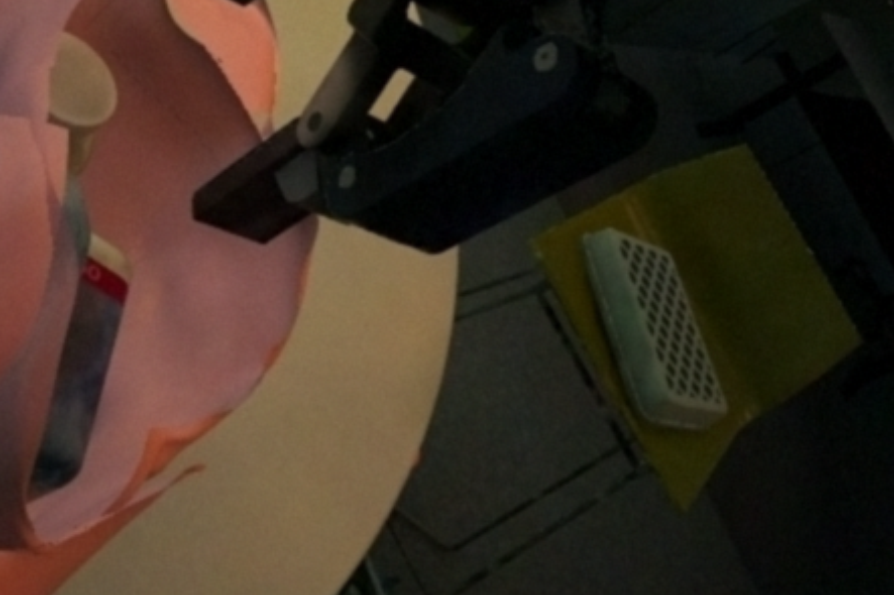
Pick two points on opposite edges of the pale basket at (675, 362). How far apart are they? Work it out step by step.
True size ≈ 31.2 cm
Opposite edges: (614, 230), (689, 431)
Size in pixels = √((689 - 614)² + (431 - 230)²) = 215 px
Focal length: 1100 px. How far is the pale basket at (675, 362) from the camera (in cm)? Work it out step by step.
Depth = focal length · true size / size in pixels = 1100 · 31.2 / 215 = 159.6 cm
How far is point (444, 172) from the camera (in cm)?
19.7
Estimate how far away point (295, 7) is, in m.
0.696
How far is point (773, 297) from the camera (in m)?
1.783
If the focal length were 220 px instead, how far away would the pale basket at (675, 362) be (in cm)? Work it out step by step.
Depth = focal length · true size / size in pixels = 220 · 31.2 / 215 = 31.9 cm
